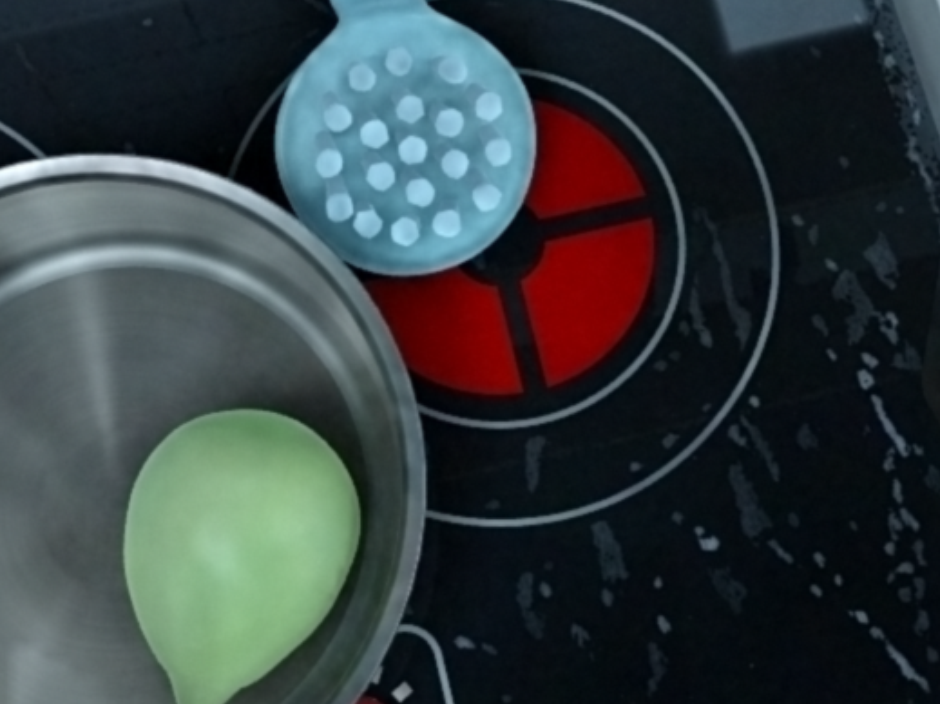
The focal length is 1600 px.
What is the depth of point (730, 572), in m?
0.244
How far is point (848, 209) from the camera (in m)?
0.259
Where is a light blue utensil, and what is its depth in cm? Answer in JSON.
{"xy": [359, 161], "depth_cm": 25.2}
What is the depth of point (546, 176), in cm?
26.4
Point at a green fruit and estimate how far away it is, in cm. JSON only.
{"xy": [232, 489], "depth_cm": 21.9}
